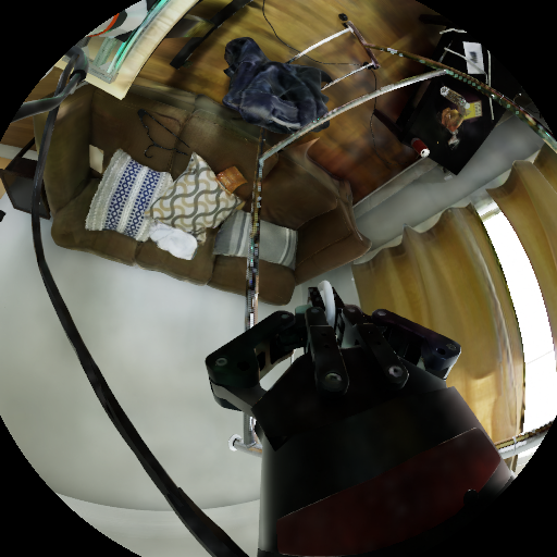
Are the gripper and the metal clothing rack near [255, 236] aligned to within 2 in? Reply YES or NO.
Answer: NO
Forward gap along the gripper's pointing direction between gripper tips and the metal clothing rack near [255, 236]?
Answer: roughly 12.6 in
